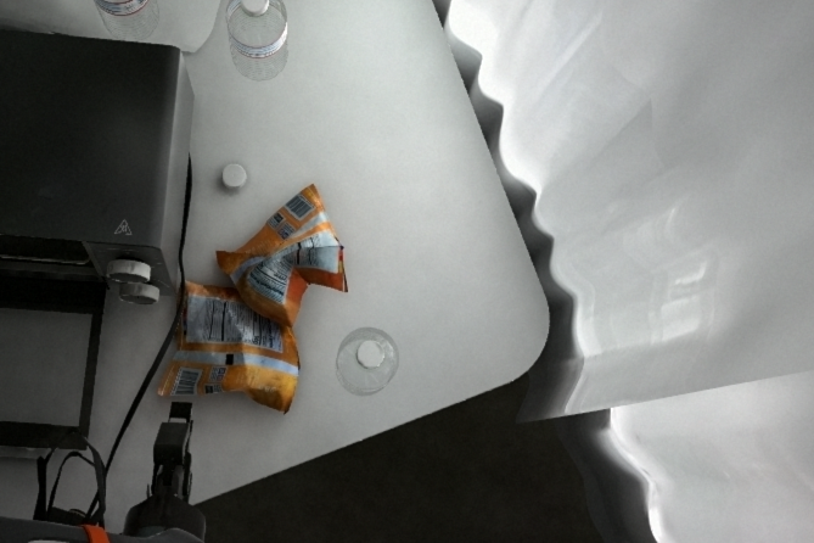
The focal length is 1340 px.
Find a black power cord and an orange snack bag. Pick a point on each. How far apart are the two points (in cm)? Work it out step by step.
Black power cord: at (153, 368), depth ≈ 141.0 cm
Orange snack bag: at (288, 253), depth ≈ 144.0 cm
Difference in the image plane ≈ 18.3 cm
Depth difference = 144.0 − 141.0 = 3.0 cm
Total distance = √(difference in the image plane² + depth difference²) = √(18.3² + 3.0²) = 18.5 cm
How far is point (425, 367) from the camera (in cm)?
149.9
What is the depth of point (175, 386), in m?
1.435
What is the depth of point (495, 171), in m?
1.543
